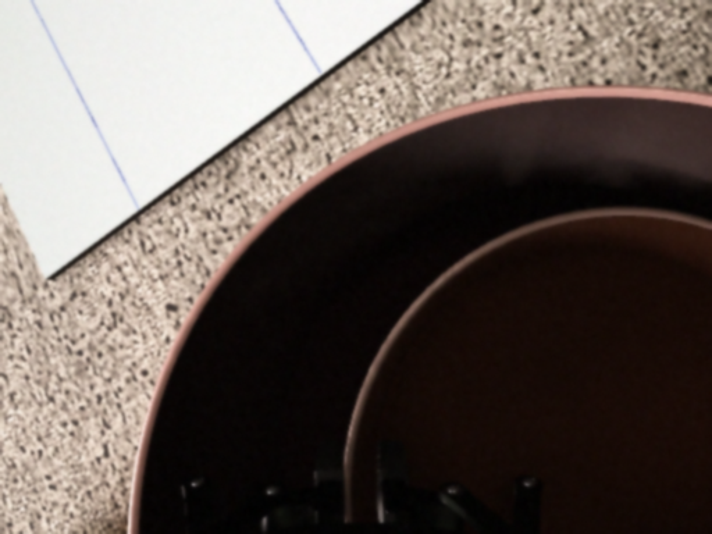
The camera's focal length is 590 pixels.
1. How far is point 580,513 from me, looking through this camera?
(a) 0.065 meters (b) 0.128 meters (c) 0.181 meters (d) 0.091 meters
c
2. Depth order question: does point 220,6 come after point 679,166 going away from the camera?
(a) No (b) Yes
b
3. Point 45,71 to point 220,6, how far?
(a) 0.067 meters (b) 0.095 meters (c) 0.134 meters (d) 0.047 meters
b
